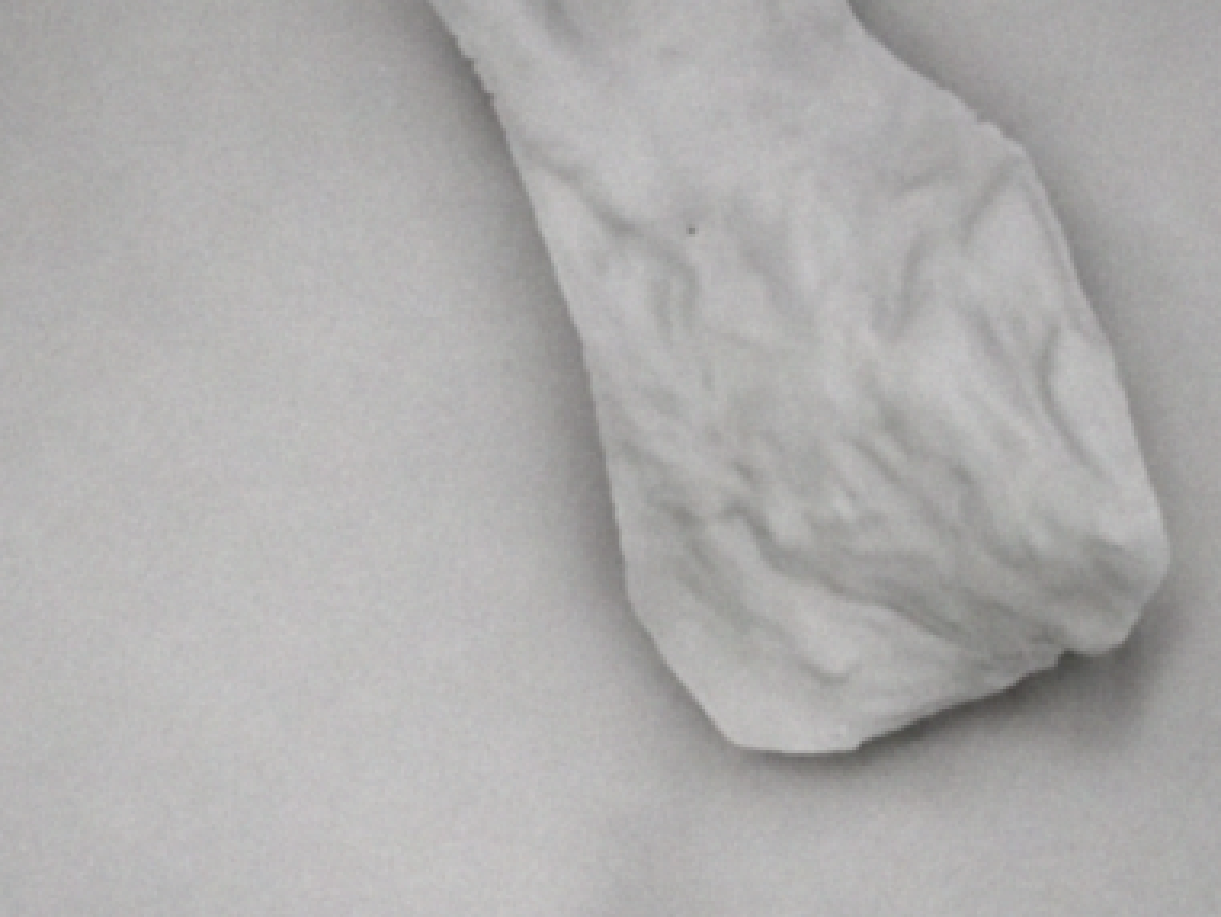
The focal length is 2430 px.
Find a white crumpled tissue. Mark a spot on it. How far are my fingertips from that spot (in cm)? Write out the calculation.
Where the fingertips would meet: at (843, 897), depth: about 9.7 cm
White crumpled tissue: at (863, 392), depth: about 18.5 cm
Ahead = object depth - fingertip depth = 18.5 - 9.7 = 8.8 cm
Right of the fingertips: about 0.5 cm
Down from the fingertips: about -3.4 cm
Total distance = sqrt(ahead^2 + right^2 + down^2) = sqrt(8.8^2 + 0.5^2 + (-3.4)^2) = 9.4 cm
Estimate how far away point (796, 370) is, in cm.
18.9
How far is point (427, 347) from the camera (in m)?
0.211
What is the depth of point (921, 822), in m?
0.217
